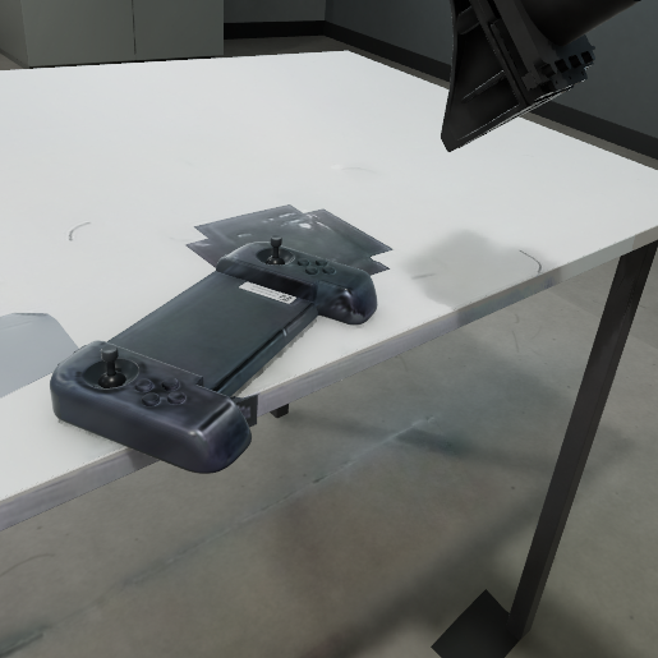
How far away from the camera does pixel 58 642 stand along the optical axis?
120.3 centimetres

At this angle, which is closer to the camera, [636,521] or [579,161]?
[579,161]

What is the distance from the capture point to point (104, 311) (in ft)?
1.826

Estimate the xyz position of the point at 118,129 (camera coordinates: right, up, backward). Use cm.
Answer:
(-23.5, 23.1, -87.7)

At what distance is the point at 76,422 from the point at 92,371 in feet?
0.097

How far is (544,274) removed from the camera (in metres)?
0.649

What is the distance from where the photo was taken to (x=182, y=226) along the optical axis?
26.68 inches

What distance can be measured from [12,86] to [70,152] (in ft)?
0.810

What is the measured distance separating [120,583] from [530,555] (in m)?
0.657

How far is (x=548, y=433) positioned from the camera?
1.623 m

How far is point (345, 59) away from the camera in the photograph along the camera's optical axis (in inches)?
50.46

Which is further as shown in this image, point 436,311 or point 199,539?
point 199,539

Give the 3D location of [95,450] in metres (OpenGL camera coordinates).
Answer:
(-0.124, -0.065, -0.438)

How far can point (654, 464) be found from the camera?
1.549 metres

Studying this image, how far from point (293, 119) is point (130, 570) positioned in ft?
2.604

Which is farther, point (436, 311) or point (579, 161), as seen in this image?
point (579, 161)

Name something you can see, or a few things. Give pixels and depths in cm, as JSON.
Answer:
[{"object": "black controller", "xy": [192, 362], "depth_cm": 48.6}]

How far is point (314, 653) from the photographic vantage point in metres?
1.184
